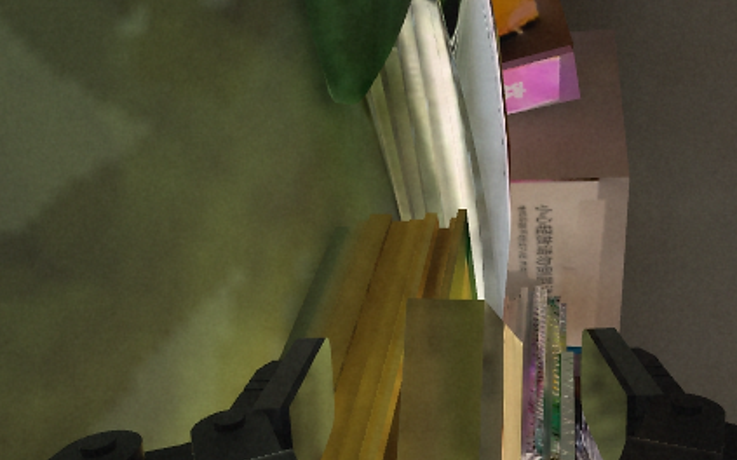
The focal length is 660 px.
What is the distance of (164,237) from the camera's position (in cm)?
16.2

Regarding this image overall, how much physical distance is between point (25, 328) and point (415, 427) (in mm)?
80

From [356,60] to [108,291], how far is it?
143 millimetres

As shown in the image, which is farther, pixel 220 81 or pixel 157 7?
pixel 220 81

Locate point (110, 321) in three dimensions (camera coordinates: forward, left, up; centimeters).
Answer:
(14.4, 5.2, -1.9)

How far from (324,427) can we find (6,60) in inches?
3.60

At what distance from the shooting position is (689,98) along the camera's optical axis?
1352mm

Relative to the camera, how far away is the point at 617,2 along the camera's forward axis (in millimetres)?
1256

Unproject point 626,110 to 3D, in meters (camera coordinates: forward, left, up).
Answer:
(1.408, -0.580, 0.269)

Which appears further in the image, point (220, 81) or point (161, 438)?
point (220, 81)

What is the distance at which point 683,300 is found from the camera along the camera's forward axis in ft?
5.763

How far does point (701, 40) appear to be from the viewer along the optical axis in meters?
1.263

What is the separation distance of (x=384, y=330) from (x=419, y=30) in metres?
0.163

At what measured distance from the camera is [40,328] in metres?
0.127

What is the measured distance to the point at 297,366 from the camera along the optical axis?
0.441 feet

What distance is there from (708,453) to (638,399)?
3.0 centimetres

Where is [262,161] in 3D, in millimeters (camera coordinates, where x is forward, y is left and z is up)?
(210, 32, 21)

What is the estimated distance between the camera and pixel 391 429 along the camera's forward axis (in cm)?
19.2

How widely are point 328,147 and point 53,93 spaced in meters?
0.143

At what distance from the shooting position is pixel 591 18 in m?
1.290
